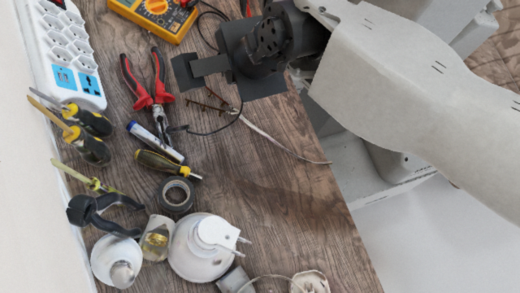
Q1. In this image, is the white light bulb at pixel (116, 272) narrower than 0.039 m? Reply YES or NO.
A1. NO

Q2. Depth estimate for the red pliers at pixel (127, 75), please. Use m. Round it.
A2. roughly 0.70 m

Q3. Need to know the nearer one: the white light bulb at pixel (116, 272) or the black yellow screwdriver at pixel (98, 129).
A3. the white light bulb

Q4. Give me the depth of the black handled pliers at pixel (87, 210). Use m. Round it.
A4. roughly 0.53 m

